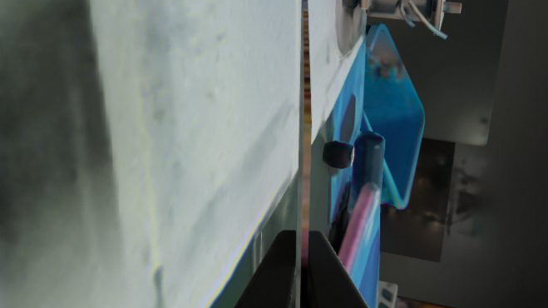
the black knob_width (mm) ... 53
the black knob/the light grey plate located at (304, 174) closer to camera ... light grey plate
